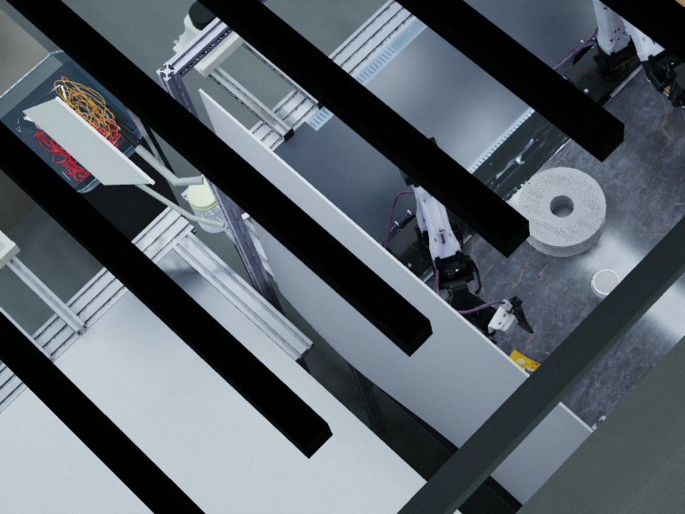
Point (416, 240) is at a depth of 4.06 metres.
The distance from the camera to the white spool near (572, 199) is 4.01 metres.
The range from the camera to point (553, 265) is 4.02 metres.
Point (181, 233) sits 4.19 metres from the camera.
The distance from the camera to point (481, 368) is 3.18 metres.
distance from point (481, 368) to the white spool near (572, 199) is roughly 0.94 metres
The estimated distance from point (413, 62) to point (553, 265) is 0.64 metres.
